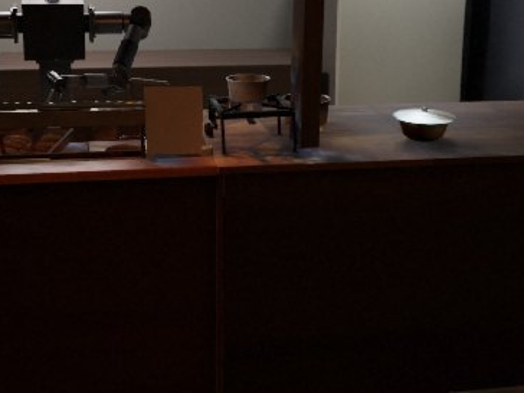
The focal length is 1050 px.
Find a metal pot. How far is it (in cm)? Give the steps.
Pixel: (245, 94)
Opposite edges: (229, 88), (267, 88)
Span in pixels = 267 - 229 = 38 px
Physical span: about 15.3 cm
Depth = focal length * physical span / span in pixels = 1050 * 15.3 / 38 = 422.8 cm
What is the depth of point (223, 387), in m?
4.261
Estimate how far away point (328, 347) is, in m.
4.322
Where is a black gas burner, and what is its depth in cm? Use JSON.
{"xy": [256, 111], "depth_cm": 410.5}
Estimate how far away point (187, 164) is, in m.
3.999
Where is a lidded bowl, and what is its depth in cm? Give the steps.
Pixel: (423, 125)
Opposite edges: (424, 106), (424, 142)
Span in pixels = 142 - 106 = 36 px
Physical span: about 15.7 cm
Depth = focal length * physical span / span in pixels = 1050 * 15.7 / 36 = 457.9 cm
